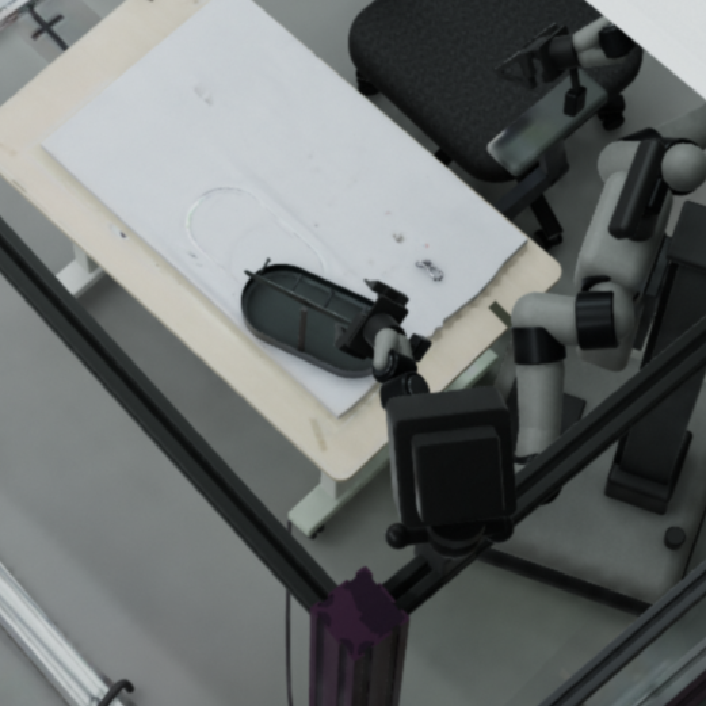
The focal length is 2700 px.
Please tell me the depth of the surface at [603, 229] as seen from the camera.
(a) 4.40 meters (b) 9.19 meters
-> a
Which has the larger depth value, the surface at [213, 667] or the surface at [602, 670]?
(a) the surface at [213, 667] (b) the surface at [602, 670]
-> a
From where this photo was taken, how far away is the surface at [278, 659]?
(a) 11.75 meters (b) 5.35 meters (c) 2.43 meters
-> b
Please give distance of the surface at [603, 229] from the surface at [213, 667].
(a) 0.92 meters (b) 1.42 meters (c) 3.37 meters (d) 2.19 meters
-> b
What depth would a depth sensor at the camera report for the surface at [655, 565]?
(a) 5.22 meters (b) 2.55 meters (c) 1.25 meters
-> a
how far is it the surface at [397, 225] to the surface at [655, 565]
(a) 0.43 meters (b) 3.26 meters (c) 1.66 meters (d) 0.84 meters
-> d
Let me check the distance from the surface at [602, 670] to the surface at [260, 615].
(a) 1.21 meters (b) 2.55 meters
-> a
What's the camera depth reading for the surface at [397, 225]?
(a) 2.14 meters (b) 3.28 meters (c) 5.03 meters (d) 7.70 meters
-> c
